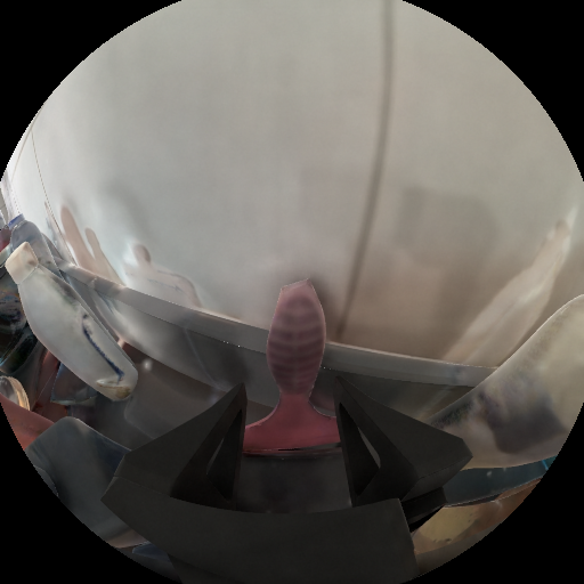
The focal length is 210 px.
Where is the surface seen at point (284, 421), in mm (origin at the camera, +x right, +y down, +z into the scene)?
(-6, 106, 155)

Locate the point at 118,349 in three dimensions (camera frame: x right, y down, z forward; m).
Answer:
(-0.200, 0.066, 0.184)

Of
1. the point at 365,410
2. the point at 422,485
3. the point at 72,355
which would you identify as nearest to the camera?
the point at 422,485

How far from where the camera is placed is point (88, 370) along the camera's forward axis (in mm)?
138

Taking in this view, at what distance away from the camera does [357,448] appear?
0.076 m

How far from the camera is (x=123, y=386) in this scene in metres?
0.182

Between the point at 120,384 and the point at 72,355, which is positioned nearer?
the point at 72,355

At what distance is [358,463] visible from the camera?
71mm

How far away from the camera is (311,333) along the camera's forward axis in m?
0.107

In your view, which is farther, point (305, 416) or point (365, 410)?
point (305, 416)

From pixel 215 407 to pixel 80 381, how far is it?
27.9 centimetres

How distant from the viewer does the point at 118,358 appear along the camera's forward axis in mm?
178

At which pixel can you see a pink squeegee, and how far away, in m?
[303, 316], 0.102 m

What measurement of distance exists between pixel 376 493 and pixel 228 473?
63 mm

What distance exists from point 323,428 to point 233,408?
12.4 centimetres

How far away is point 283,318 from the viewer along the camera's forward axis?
0.332 ft

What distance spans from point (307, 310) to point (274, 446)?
152 millimetres

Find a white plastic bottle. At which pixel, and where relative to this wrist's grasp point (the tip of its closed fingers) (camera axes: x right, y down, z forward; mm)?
[56, 309], offset (-198, -37, -5)

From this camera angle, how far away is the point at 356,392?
8.0cm
